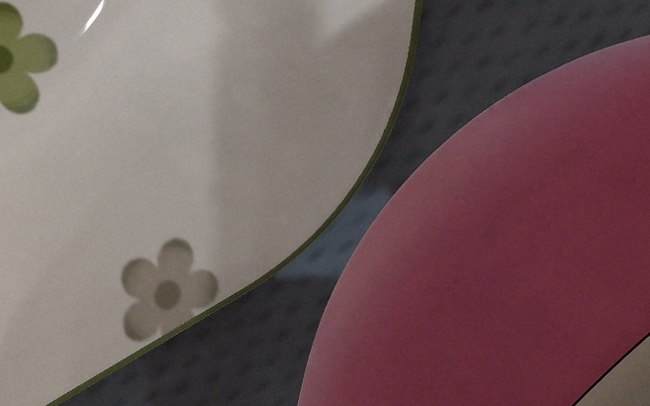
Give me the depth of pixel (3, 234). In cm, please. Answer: 13.8 centimetres
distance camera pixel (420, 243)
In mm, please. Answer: 82 millimetres
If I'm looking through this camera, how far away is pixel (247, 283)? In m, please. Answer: 0.136 metres
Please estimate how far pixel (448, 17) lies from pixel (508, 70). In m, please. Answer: 0.018 metres
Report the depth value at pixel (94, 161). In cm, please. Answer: 14.0 centimetres
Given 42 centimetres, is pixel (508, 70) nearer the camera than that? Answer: yes
